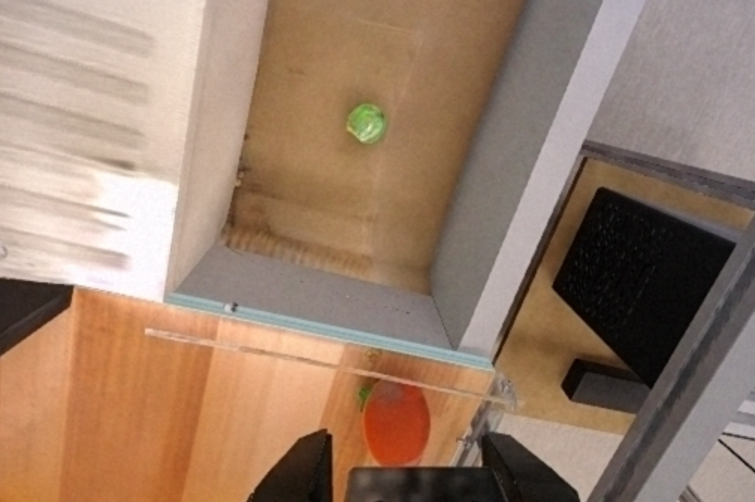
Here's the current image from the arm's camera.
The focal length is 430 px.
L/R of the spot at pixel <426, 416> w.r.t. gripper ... right
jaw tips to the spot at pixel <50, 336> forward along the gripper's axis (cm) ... 5
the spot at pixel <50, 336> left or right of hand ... left
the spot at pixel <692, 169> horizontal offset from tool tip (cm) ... 26 right
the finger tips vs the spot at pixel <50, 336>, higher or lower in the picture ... lower
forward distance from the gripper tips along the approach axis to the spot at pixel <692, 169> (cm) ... 23
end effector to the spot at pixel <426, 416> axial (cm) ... 5
